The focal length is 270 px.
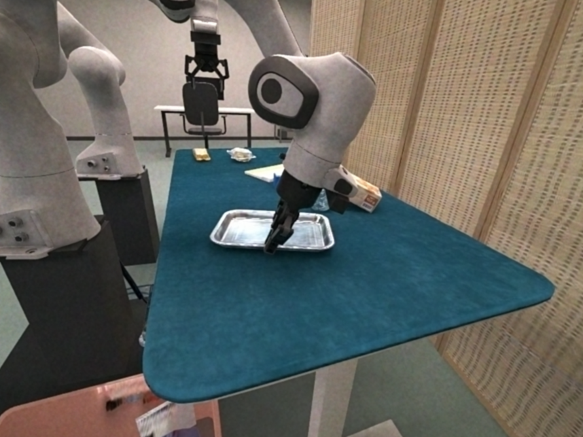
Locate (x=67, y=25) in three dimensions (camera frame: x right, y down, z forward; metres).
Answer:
(-0.633, -0.550, 0.790)

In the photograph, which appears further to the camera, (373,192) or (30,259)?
(373,192)

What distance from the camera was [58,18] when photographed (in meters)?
0.773

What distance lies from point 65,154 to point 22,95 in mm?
113

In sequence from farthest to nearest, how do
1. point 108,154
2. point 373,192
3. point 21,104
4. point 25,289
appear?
point 108,154 > point 373,192 > point 25,289 > point 21,104

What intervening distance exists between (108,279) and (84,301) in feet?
0.205

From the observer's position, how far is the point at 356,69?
35.5 centimetres

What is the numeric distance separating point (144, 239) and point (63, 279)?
53.4 cm

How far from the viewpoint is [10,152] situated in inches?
18.00

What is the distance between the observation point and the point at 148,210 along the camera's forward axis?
1.070 m

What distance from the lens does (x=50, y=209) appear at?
1.665ft

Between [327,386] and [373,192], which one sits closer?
[327,386]

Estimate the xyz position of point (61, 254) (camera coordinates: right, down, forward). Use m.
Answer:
(-0.428, 0.067, 0.516)

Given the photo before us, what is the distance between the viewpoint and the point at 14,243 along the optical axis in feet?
1.673

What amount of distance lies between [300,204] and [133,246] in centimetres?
88.8

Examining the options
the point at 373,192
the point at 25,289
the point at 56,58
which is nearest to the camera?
the point at 56,58

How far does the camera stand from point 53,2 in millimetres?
439

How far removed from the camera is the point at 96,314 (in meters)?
0.602

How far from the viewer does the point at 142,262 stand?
3.637 ft

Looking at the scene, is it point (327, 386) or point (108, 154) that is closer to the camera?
point (327, 386)

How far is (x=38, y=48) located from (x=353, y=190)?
568 mm

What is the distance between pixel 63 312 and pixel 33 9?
549 mm

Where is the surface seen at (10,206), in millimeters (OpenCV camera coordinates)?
(-492, -21, 487)
